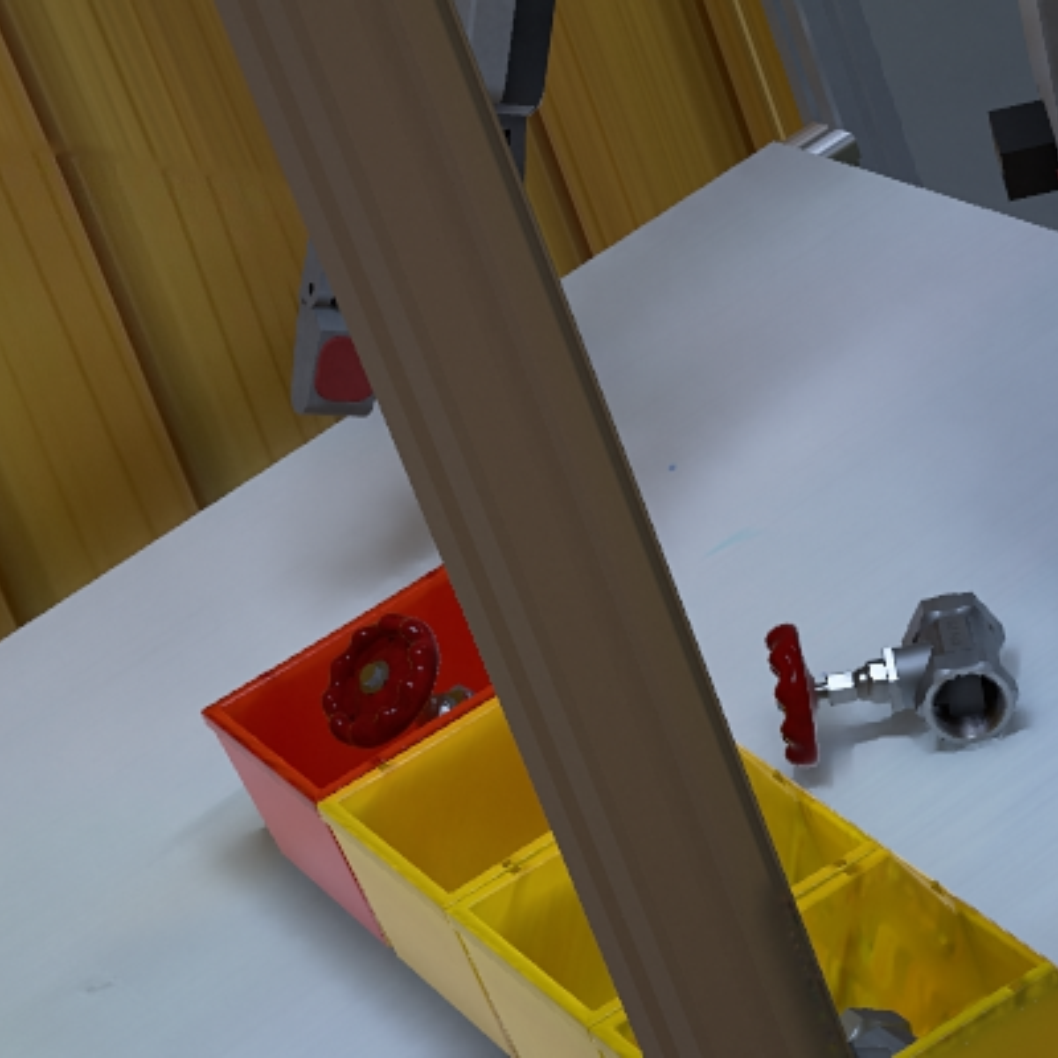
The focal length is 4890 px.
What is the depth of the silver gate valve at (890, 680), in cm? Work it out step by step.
Physical span ≈ 9.5 cm
Opposite edges: (775, 702), (999, 661)
Span in pixels = √((999 − 775)² + (702 − 661)²) = 228 px
Depth = focal length × physical span ÷ span in pixels = 4890 × 9.5 ÷ 228 = 203.8 cm
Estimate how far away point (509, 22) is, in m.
2.118
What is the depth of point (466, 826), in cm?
208.0
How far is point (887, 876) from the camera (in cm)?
187.5
